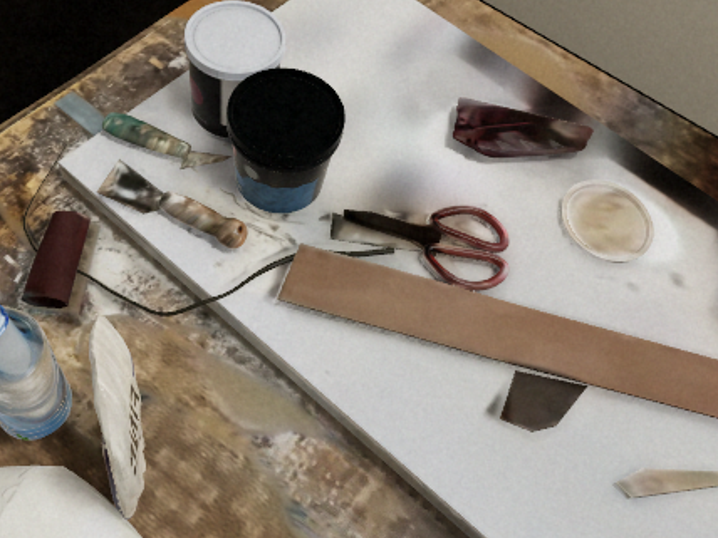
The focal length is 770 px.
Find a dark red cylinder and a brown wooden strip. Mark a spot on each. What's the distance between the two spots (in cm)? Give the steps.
Dark red cylinder: at (61, 258), depth ≈ 82.0 cm
Brown wooden strip: at (460, 329), depth ≈ 82.2 cm
Offset in the image plane ≈ 43.2 cm
Depth offset = 82.2 - 82.0 = 0.2 cm
Total distance = √(offset in the image plane² + depth offset²) = √(43.2² + 0.2²) = 43.2 cm
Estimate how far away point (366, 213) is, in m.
0.887
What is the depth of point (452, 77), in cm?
103.8
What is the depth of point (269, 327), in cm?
80.2
